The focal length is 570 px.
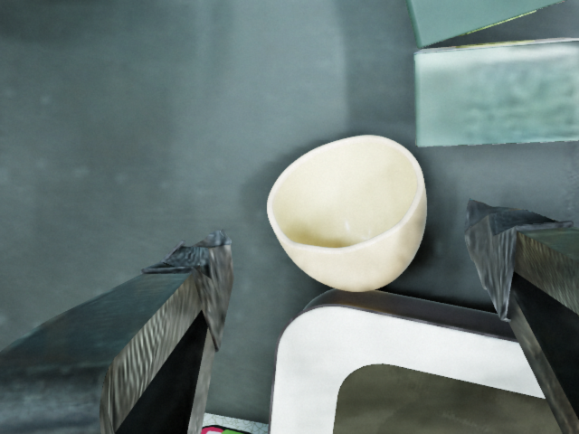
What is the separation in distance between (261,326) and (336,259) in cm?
7.4

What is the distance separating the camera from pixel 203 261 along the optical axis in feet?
0.417

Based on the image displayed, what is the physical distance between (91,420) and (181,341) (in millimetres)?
52

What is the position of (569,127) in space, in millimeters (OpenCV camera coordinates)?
(62, -20, 126)

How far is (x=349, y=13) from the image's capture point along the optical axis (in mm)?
168

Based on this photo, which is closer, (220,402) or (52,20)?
(52,20)

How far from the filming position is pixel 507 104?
128 mm

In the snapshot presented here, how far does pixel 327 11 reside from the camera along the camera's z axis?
0.169 meters

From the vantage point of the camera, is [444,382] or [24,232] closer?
[444,382]

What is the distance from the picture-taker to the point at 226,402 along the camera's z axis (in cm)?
22.2

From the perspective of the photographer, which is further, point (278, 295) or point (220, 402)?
point (220, 402)

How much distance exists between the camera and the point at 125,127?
0.651 feet

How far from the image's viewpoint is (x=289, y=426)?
17.5cm

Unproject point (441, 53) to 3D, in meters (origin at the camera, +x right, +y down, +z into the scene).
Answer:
(0.034, -0.037, 0.129)

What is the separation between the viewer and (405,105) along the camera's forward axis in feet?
0.562

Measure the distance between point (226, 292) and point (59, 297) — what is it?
11.7 centimetres

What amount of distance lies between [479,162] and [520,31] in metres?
0.038
